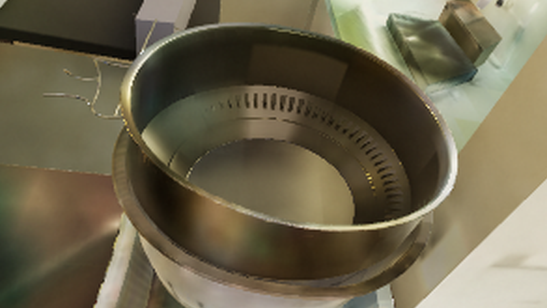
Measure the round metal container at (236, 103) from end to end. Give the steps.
Physical size: about 23.3 cm
Edges: (128, 152), (456, 152)
Size in pixels = 456 - 128 = 328 px
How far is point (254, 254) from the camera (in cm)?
24.6
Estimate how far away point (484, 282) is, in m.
0.402
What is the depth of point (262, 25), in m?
0.364
